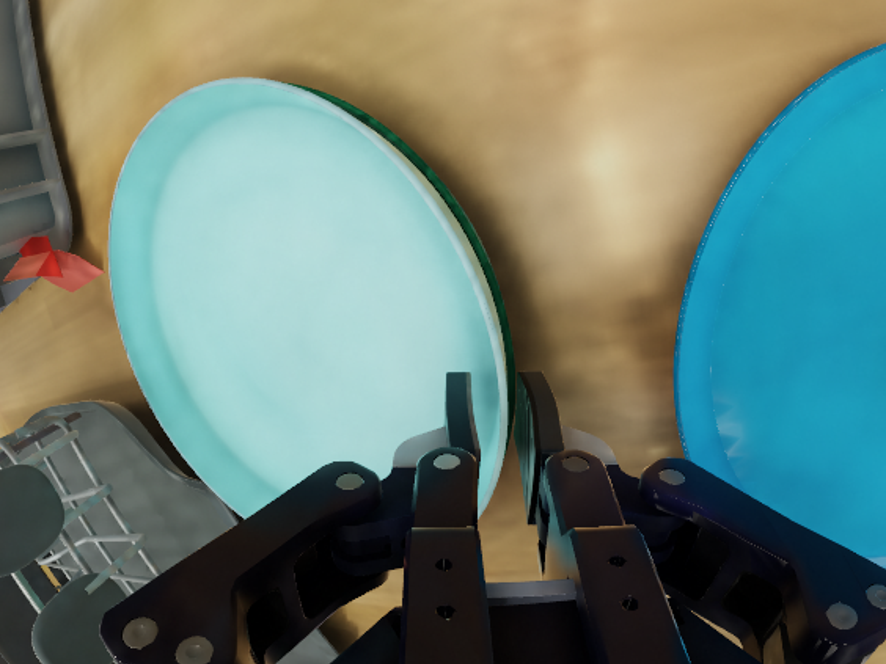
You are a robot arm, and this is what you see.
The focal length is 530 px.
Which way and how far, on each of its three axes, should the hand travel to reach the point at 292,416, in centimeters? Round it.
Left: 8cm, then down: 3cm, then forward: 5cm.
Is the point at 161,355 less than 30cm from the gripper's fingertips? Answer yes or no.
Yes.
